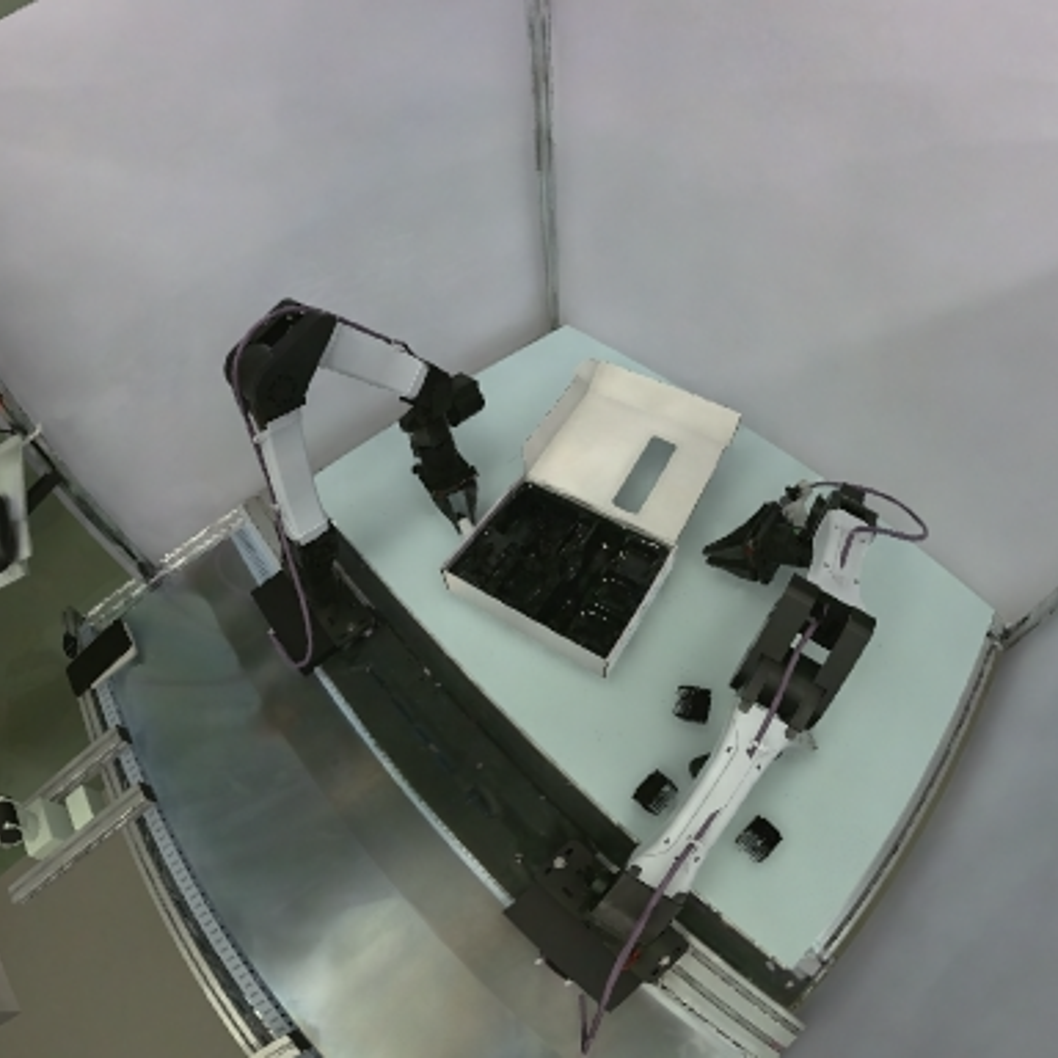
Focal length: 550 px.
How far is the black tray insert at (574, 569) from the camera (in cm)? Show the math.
Real span ≈ 25.6 cm
Opposite edges: (487, 521), (638, 605)
Span in the image = √((638 - 487)² + (605 - 521)²) = 173 px
Distance from the camera = focal length × real span / span in the image = 550 × 25.6 / 173 = 81.4 cm
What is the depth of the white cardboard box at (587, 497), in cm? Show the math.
Real span ≈ 27.6 cm
Opposite edges: (524, 461), (677, 550)
Span in the image = √((677 - 524)² + (550 - 461)²) = 177 px
Distance from the camera = focal length × real span / span in the image = 550 × 27.6 / 177 = 85.8 cm
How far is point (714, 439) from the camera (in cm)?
85.8
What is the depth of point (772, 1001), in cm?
44.2
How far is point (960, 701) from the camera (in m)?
0.66
